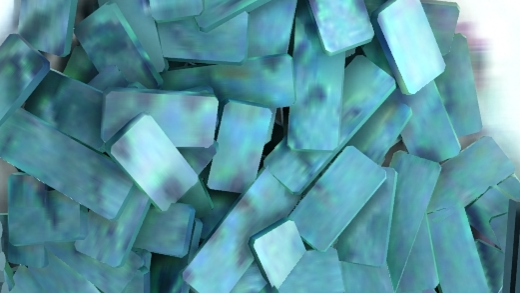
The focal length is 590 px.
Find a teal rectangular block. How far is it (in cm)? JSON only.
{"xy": [125, 50], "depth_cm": 12.9}
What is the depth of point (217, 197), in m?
0.142
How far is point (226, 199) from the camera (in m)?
0.142
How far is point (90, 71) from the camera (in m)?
0.134
